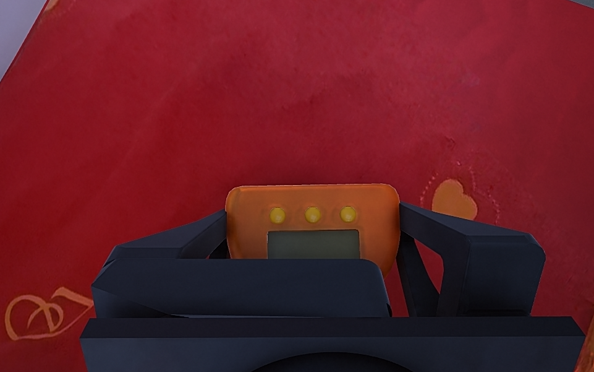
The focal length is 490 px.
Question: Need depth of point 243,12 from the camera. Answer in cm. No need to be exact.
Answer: Approximately 31 centimeters.

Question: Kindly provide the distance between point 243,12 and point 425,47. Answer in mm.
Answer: Approximately 115 millimeters.

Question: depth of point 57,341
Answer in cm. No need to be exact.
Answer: Approximately 27 centimeters.

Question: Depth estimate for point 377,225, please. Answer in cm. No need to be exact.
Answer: Approximately 19 centimeters.

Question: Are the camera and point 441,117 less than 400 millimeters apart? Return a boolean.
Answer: True

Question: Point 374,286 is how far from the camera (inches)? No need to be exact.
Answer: Approximately 4 inches.

